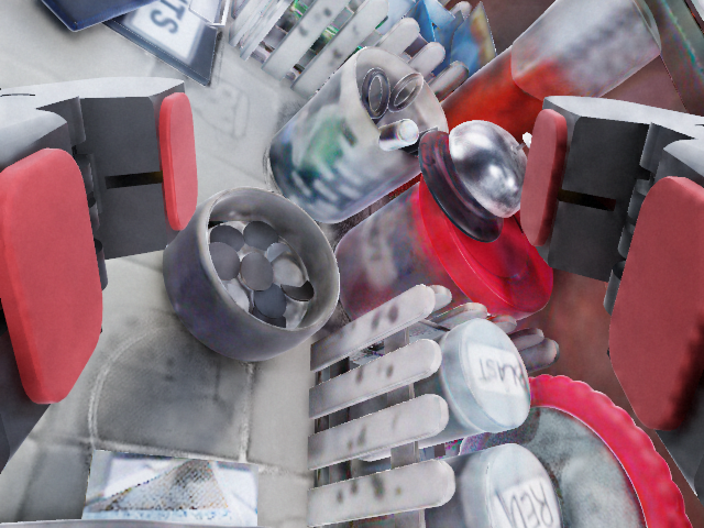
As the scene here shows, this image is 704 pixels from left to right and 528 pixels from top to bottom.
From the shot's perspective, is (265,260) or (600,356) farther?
(600,356)

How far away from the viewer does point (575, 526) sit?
10.33 inches

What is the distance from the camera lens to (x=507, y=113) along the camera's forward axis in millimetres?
395

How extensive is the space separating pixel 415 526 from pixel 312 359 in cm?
12.7

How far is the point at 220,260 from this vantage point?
1.000ft

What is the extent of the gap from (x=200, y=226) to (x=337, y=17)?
0.224m

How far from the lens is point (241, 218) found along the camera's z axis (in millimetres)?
338

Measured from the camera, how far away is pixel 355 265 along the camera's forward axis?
0.368 meters

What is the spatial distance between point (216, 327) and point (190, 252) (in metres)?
0.041

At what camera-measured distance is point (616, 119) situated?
119mm

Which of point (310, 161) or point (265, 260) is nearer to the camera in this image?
point (265, 260)

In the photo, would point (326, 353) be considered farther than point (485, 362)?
Yes

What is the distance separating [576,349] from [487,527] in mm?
172

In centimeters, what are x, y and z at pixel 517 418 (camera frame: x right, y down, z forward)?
(8.4, 7.9, 27.3)

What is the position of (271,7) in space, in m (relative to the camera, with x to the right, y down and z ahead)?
(-0.060, -0.191, 0.398)

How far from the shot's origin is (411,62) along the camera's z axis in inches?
17.12

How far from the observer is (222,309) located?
0.270 m
